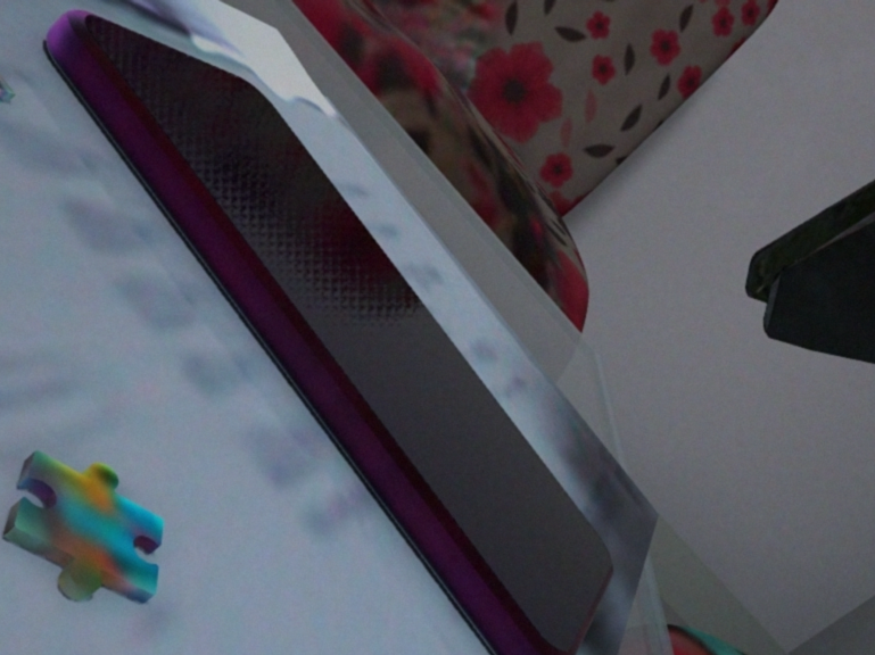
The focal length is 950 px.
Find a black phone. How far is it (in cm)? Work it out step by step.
Location: (405, 400)
Edge pixels: (124, 27), (581, 642)
Size in the image = √((581 − 124)² + (642 − 27)²) = 766 px
Physical size ≈ 16.7 cm
Depth = focal length × physical size / size in the image = 950 × 16.7 / 766 = 20.7 cm
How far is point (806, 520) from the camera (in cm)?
190.9
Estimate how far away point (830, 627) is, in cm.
200.6
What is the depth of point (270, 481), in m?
0.159
